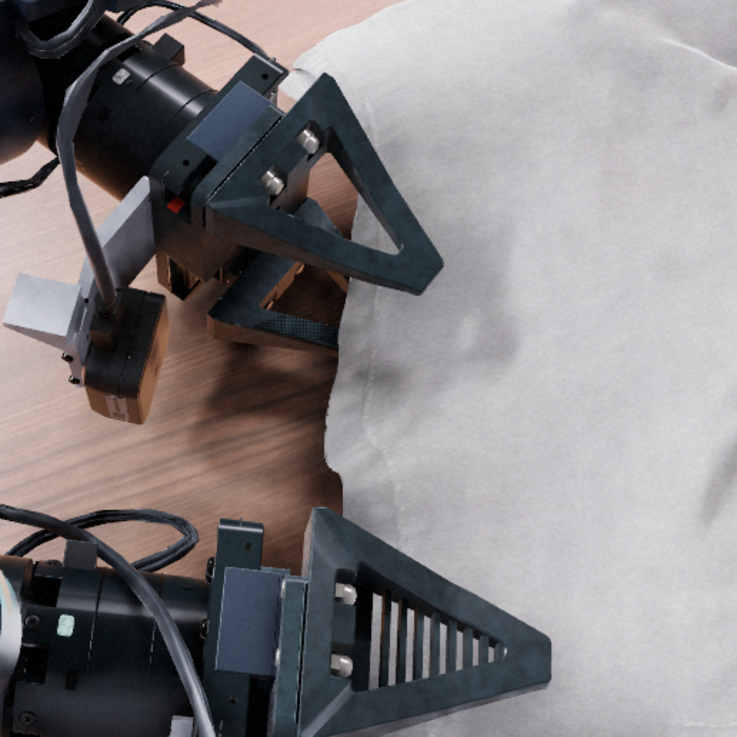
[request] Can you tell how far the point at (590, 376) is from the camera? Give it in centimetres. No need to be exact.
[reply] 52 centimeters
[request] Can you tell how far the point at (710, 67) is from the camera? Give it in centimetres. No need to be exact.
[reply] 59 centimeters
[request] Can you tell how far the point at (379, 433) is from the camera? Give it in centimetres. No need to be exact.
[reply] 52 centimeters
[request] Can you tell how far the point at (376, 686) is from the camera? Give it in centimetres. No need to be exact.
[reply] 48 centimeters
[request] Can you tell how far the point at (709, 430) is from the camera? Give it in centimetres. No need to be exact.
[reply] 50 centimeters
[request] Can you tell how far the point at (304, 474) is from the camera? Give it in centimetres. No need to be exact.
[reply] 58 centimeters
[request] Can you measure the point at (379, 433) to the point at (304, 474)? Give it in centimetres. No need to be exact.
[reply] 7 centimeters
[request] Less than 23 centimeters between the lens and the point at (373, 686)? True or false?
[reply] false
